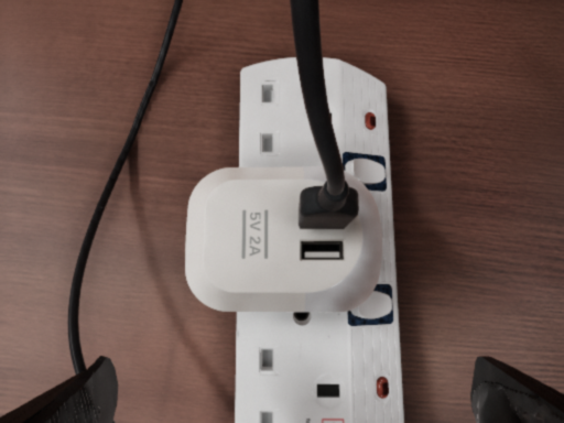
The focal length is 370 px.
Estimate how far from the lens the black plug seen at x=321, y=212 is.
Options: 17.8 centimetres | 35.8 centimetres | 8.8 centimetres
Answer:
8.8 centimetres
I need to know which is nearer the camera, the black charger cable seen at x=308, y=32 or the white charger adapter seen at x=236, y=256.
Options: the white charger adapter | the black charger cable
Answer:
the black charger cable
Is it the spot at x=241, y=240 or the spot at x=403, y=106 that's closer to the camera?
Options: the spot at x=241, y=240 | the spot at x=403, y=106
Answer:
the spot at x=241, y=240
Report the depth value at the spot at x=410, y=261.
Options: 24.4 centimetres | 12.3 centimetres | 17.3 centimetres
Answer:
17.3 centimetres
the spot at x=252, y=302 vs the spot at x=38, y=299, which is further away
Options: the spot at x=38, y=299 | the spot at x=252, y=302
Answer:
the spot at x=38, y=299
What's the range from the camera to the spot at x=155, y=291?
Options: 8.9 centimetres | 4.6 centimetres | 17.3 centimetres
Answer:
17.3 centimetres
